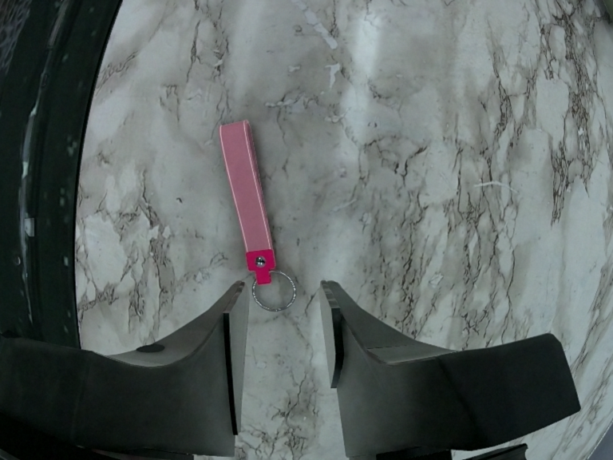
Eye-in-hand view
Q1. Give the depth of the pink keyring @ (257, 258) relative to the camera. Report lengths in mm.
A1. approx. 196 millimeters

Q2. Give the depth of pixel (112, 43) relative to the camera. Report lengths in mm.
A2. approx. 178 millimeters

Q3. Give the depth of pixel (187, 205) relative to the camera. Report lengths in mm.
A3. approx. 199 millimeters

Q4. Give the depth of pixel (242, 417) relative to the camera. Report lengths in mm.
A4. approx. 226 millimeters

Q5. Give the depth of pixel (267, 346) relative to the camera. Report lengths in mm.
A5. approx. 215 millimeters

